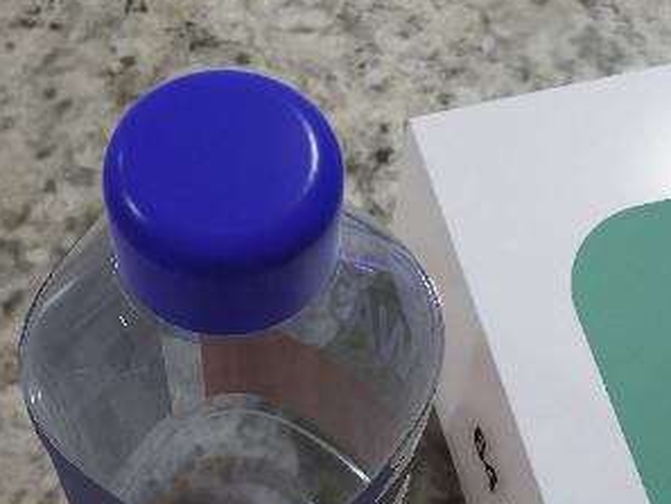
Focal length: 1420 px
Estimate, in the real 3D scene, the distance from the spot at column 378, row 39 to the spot at column 141, row 215. Reply in plain English.
=> A straight line from the spot at column 378, row 39 to the spot at column 141, row 215 would be 244 millimeters long.
How far is the spot at column 141, row 215 from where the picture was taken? Reply in plain English.
=> The spot at column 141, row 215 lies at roughly 172 millimeters from the camera.
How far away from the viewer does the spot at column 378, row 39 sit? Reply in plain English.
=> The image puts the spot at column 378, row 39 at a depth of 407 millimeters.
Where along the depth axis is the spot at column 242, row 30, counting from the camera? Reply in plain English.
=> The distance between the lens and the spot at column 242, row 30 is 407 millimeters.
I want to know how far the spot at column 387, row 220 is from the camera. Reply in plain English.
=> The distance between the lens and the spot at column 387, row 220 is 379 millimeters.
